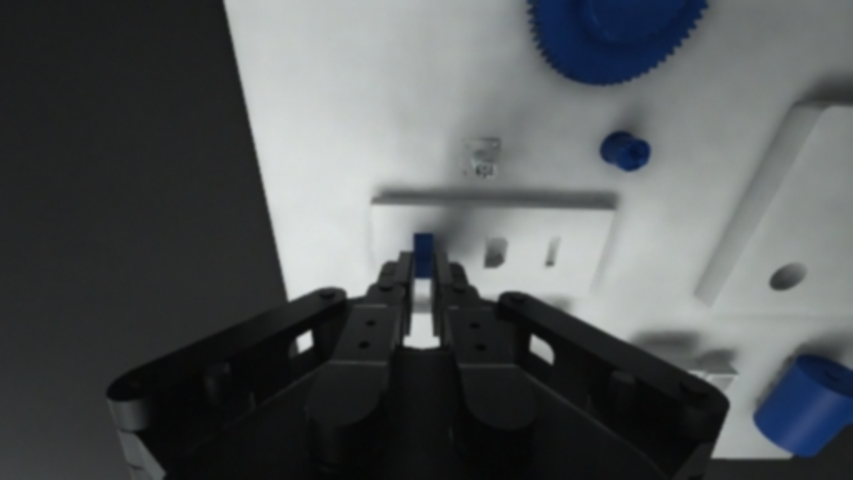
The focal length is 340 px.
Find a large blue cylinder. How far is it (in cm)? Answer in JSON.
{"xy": [797, 414], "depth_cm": 21.2}
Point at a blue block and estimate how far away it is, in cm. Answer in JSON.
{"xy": [427, 240], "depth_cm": 16.0}
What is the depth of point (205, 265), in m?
0.19
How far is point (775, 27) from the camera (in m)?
0.13
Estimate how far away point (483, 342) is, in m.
0.08
